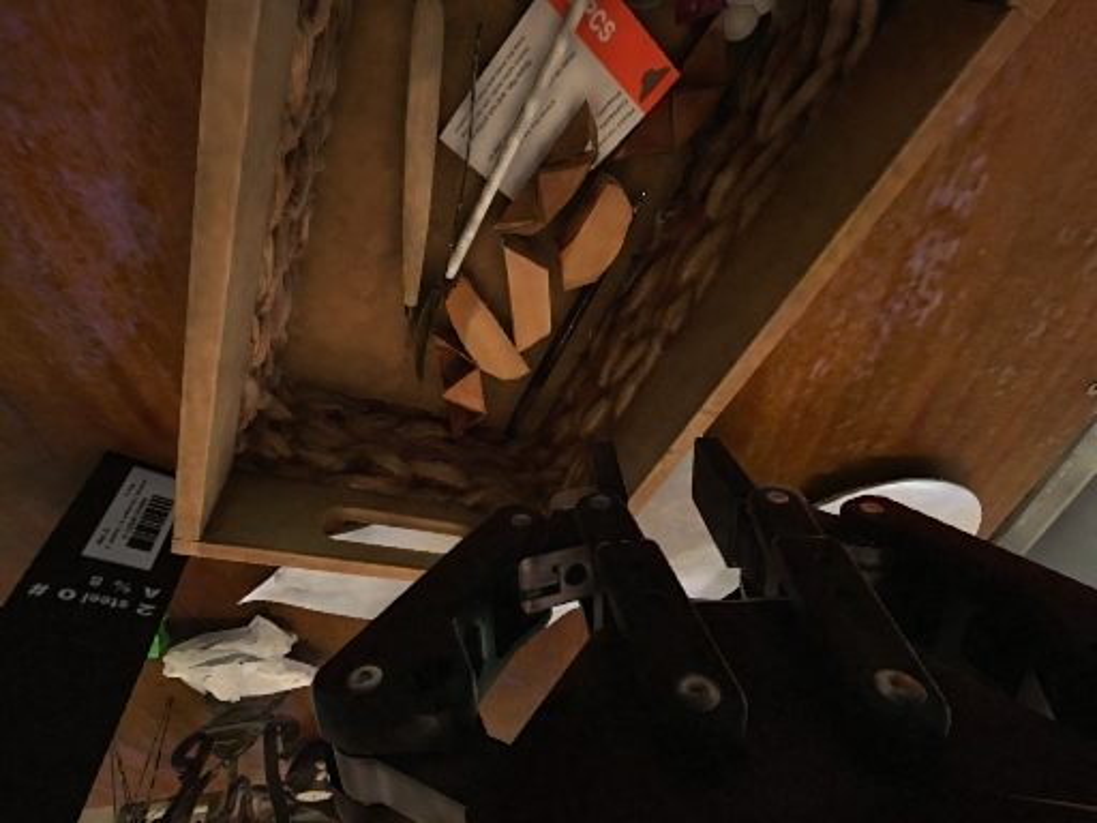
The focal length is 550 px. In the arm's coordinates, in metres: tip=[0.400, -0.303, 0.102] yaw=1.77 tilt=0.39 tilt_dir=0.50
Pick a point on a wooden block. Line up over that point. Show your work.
Wooden block: at (532, 324)
Going straight down, the gripper lands at: (577, 269)
Offset right in the image: about -0.024 m
Offset up in the image: about -0.030 m
Image right, in the arm's axes = (cos(yaw), sin(yaw)) = (cos(1.77), sin(1.77)) = (-0.198, 0.980)
Image up, in the arm's axes = (-sin(yaw), cos(yaw)) = (-0.980, -0.198)
Move = offset right * image right + offset up * image up = -0.024 * (-0.198, 0.980) + (-0.030) * (-0.980, -0.198) = (0.034, -0.018) m
Target = tip + move = (0.400, -0.303) + (0.034, -0.018) = (0.434, -0.321) m
Distance to move = sqrt(0.034^2 + (-0.018)^2) = 0.038 m
Lined up before the move (within 0.02 m)? 0.038 >= 0.02, so no
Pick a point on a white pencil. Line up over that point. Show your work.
White pencil: at (532, 101)
Going straight down, the gripper lands at: (577, 269)
Offset right in the image: about -0.018 m
Offset up in the image: about 0.074 m
Image right, in the arm's axes = (cos(yaw), sin(yaw)) = (cos(1.77), sin(1.77)) = (-0.198, 0.980)
Image up, in the arm's axes = (-sin(yaw), cos(yaw)) = (-0.980, -0.198)
Move = offset right * image right + offset up * image up = -0.018 * (-0.198, 0.980) + 0.074 * (-0.980, -0.198) = (-0.069, -0.032) m
Target = tip + move = (0.400, -0.303) + (-0.069, -0.032) = (0.331, -0.335) m
Distance to move = sqrt((-0.069)^2 + (-0.032)^2) = 0.076 m
Lined up before the move (within 0.02 m)? 0.076 >= 0.02, so no
